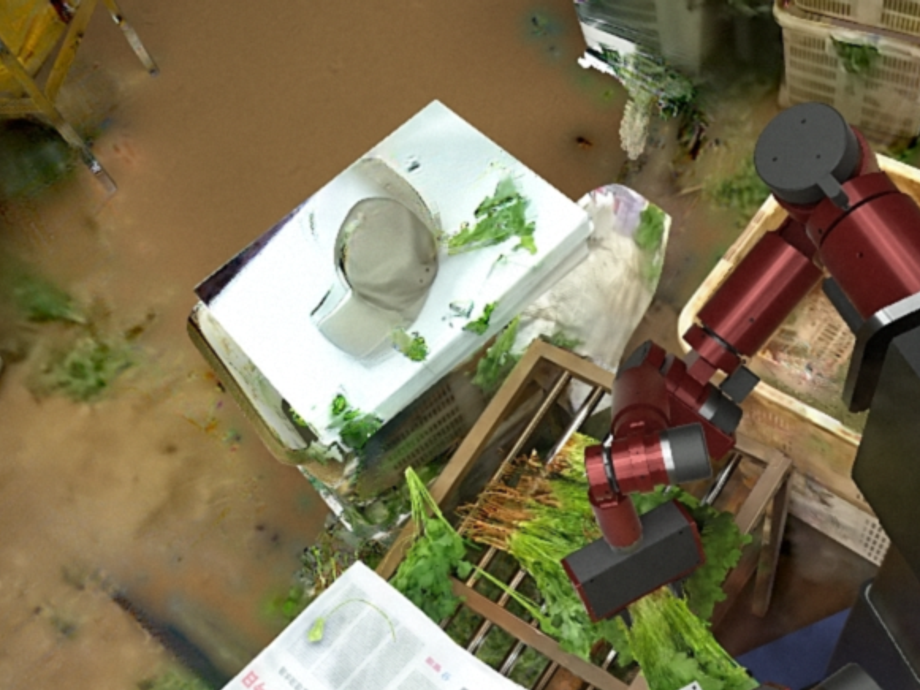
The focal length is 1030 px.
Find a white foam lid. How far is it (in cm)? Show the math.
Location: (471, 344)
Edges: (369, 424), (587, 247)
Size in the image = √((587 − 369)² + (424 − 247)²) = 281 px
True size ≈ 47.7 cm
Depth = focal length × true size / size in the image = 1030 × 47.7 / 281 = 174.8 cm
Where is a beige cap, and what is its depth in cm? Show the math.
Location: (379, 258)
Edges: (318, 330), (417, 217)
Size in the image = √((417 − 318)² + (330 − 217)²) = 150 px
True size ≈ 25.2 cm
Depth = focal length × true size / size in the image = 1030 × 25.2 / 150 = 173.0 cm
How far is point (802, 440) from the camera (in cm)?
178.8
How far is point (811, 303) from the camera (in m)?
2.029
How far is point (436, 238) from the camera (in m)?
1.773
